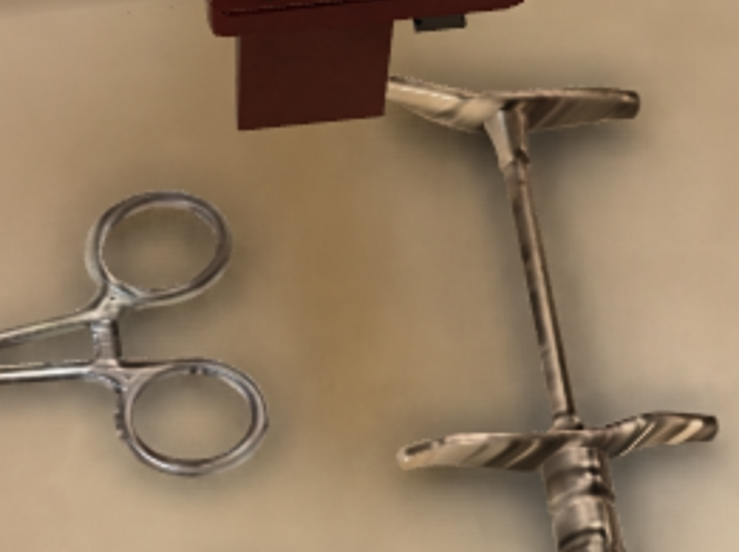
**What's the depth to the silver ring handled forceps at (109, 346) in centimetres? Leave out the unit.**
67.0

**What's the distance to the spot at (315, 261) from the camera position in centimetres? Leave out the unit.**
68.8

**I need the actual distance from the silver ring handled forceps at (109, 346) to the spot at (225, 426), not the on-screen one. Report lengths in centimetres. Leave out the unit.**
2.7

